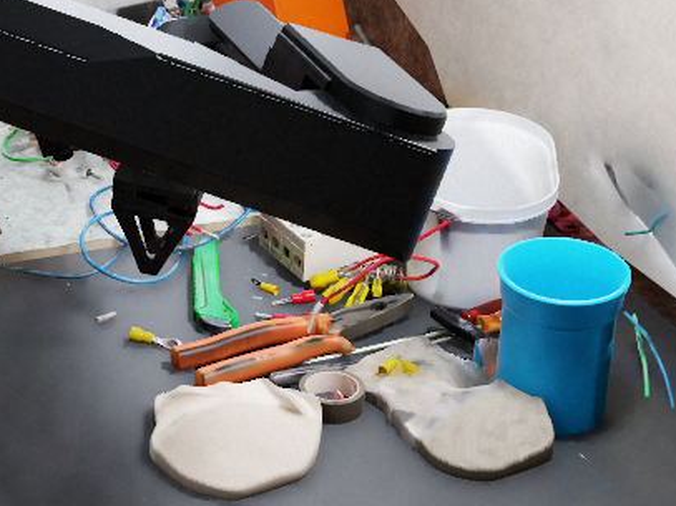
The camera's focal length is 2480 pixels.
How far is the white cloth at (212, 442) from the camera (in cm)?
191.8
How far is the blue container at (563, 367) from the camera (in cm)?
197.9
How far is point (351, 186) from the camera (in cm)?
164.5
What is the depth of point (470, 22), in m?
2.291
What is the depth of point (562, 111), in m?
2.179
